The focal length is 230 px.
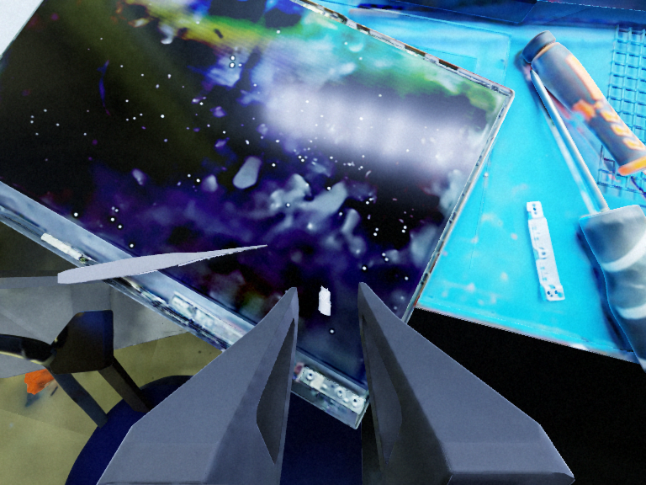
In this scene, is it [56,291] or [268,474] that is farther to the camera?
[56,291]

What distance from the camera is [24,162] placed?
14.0 centimetres

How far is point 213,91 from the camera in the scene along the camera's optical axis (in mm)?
142

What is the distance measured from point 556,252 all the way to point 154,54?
27.8 cm

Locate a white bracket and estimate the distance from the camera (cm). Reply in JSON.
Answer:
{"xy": [544, 260], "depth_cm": 13.1}

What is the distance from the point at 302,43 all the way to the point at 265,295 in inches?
6.25

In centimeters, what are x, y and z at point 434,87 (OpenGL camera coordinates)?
(6.8, 9.5, -13.9)

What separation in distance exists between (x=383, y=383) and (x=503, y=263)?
0.343 ft

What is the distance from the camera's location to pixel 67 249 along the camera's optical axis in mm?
134

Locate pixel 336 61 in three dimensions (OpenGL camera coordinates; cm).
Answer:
(0.9, 11.3, -14.3)

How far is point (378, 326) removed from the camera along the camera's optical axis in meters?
0.07

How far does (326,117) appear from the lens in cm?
13.8

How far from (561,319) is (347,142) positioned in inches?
6.30

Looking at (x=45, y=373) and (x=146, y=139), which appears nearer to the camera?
(x=146, y=139)

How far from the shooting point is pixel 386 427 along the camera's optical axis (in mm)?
79

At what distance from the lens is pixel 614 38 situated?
0.487 feet

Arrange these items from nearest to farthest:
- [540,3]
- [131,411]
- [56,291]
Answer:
[540,3] → [131,411] → [56,291]

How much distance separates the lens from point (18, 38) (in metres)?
0.15

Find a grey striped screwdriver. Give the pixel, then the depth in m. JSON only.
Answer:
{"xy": [624, 285], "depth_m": 0.115}
